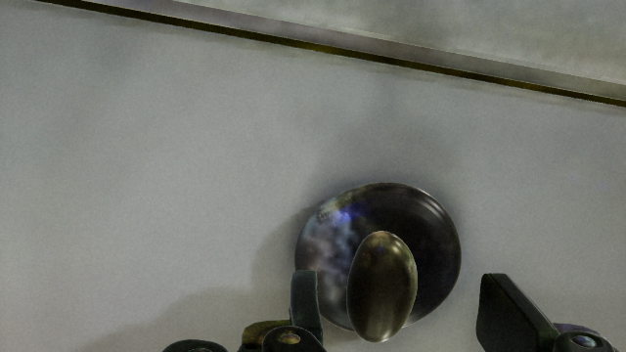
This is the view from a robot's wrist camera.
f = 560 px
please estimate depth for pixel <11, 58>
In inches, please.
7
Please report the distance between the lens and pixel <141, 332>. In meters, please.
0.20
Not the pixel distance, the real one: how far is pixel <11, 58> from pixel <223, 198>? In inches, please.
3
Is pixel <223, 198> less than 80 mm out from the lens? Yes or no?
No.
